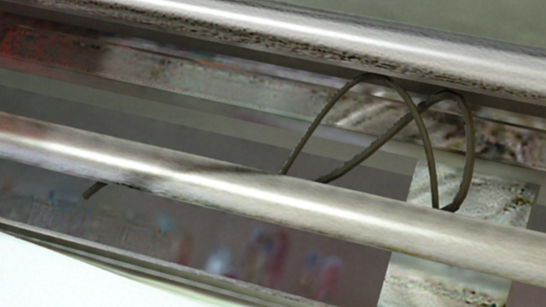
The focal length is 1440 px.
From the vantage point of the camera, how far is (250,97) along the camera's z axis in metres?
0.697

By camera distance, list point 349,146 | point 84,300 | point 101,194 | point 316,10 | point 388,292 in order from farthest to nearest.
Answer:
point 101,194 > point 349,146 > point 388,292 > point 316,10 > point 84,300

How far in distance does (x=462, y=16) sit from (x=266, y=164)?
58.2 cm

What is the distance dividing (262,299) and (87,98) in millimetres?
346

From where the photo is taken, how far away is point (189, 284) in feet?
1.910

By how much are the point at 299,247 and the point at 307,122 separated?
21.00 inches

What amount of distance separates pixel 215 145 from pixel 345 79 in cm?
59.2

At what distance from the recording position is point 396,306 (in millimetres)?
686

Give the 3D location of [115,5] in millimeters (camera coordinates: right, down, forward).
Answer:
(-74, -69, 675)

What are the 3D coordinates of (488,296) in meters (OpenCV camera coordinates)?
(0.101, 0.067, 0.672)

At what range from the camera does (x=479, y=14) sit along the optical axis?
66.8cm

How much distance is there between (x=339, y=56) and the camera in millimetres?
633

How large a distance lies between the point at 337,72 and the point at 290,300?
0.173 m

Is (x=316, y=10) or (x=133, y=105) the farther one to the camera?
(x=133, y=105)

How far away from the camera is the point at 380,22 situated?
2.062 ft

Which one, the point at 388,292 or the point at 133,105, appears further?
the point at 133,105

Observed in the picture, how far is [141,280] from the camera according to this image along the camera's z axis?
1.765 feet

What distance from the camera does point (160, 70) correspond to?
0.718 metres

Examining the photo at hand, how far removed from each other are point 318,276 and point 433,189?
1.861ft

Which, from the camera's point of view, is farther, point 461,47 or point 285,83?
point 285,83

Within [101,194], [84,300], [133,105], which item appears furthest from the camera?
[101,194]

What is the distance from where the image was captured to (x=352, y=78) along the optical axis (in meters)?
0.673

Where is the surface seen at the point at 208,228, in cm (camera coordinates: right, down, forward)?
(-5.6, 6.5, 124.4)
